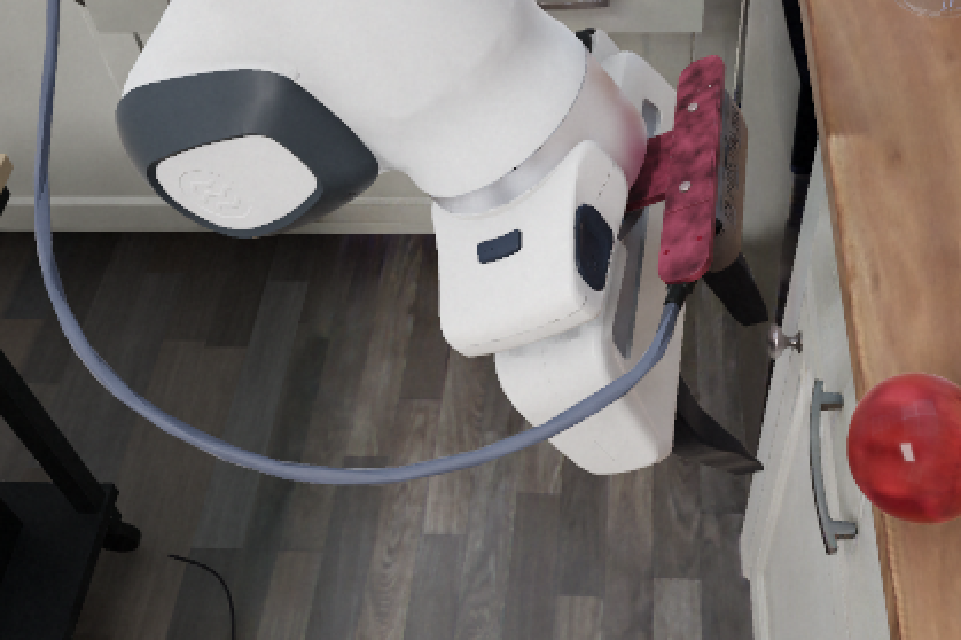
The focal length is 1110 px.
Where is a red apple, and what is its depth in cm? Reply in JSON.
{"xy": [916, 469], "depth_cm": 55.8}
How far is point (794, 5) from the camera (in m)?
1.010
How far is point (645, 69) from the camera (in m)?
0.535
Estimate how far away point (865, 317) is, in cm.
70.3
